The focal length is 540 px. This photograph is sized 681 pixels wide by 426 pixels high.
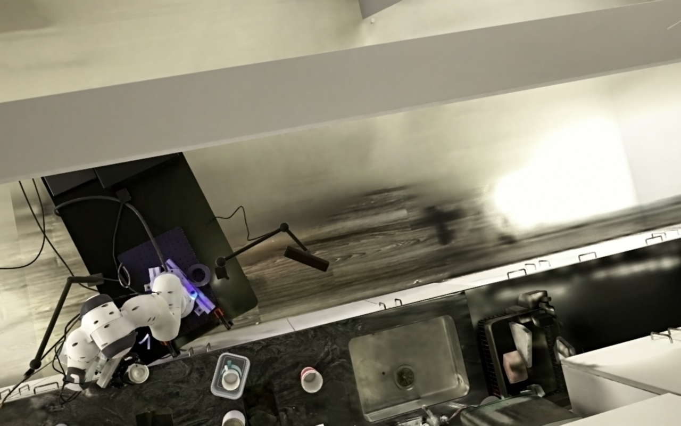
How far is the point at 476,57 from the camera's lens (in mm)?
1143

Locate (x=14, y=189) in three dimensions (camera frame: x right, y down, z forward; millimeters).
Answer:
(-1872, -136, 3126)

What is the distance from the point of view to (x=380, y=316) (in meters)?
2.511

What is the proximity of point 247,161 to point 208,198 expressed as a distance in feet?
1.081

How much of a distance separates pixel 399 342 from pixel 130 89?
6.470 ft

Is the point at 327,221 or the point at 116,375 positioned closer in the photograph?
the point at 116,375

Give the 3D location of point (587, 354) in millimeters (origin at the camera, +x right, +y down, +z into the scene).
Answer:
(964, 552, 2131)

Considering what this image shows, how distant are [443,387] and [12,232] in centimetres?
252.3

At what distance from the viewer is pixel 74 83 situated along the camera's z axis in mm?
3239

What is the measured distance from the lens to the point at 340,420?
2.434 m

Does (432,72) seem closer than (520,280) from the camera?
Yes

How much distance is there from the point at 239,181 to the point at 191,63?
787mm

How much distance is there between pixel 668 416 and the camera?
1414 millimetres

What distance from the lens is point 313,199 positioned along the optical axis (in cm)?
339.0

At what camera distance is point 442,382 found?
2.670m

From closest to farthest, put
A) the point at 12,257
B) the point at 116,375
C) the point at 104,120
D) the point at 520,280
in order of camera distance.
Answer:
1. the point at 104,120
2. the point at 116,375
3. the point at 520,280
4. the point at 12,257

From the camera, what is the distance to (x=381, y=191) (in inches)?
136.32
